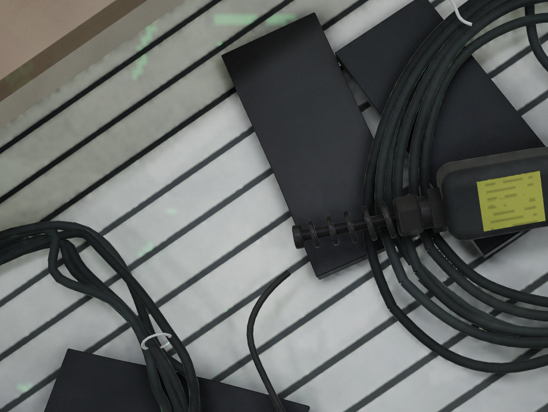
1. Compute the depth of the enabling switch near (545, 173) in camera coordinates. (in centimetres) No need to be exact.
54
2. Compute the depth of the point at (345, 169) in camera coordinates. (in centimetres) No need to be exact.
61
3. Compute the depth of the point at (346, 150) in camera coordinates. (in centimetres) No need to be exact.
61
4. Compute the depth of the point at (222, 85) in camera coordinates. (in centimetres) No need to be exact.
65
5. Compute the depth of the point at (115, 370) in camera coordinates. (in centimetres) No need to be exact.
60
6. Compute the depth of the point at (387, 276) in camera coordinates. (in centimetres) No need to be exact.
60
